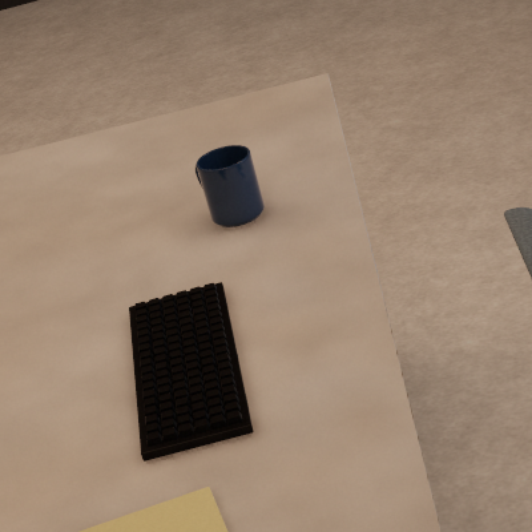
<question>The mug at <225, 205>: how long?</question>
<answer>About 12 cm</answer>
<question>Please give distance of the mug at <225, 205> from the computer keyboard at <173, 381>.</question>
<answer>About 42 cm</answer>
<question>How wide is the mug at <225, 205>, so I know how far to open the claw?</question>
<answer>About 8 cm</answer>
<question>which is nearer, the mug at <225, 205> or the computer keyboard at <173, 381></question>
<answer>The computer keyboard</answer>
